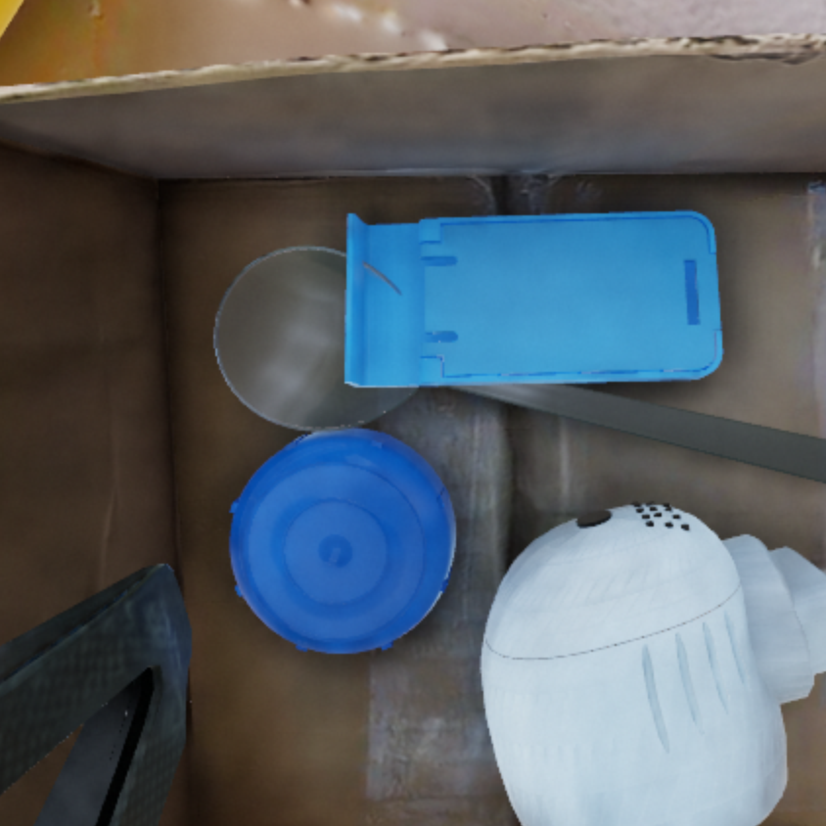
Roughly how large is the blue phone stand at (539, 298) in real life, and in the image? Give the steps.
Physical size ≈ 7.9 cm
Edges: (346, 300), (718, 298)
Apparent size = √((718 − 346)² + (300 − 298)²) = 372 px
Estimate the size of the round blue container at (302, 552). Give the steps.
Physical size ≈ 4.9 cm
Edges: (229, 541), (456, 541)
Apparent size = 456 − 229 = 227 px
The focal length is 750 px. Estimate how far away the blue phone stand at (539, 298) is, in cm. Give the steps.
Depth = focal length × physical size ÷ apparent size = 750 × 7.9 ÷ 372 = 15.9 cm
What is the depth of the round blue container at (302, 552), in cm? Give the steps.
Depth = focal length × physical size ÷ apparent size = 750 × 4.9 ÷ 227 = 16.2 cm
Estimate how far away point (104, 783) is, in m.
0.08
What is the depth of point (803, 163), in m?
0.16
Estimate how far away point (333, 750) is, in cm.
18.0
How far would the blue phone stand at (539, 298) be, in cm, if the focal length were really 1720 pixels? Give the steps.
Depth = focal length × physical size ÷ apparent size = 1720 × 7.9 ÷ 372 = 36.5 cm
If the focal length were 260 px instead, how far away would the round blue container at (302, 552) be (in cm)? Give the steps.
Depth = focal length × physical size ÷ apparent size = 260 × 4.9 ÷ 227 = 5.6 cm
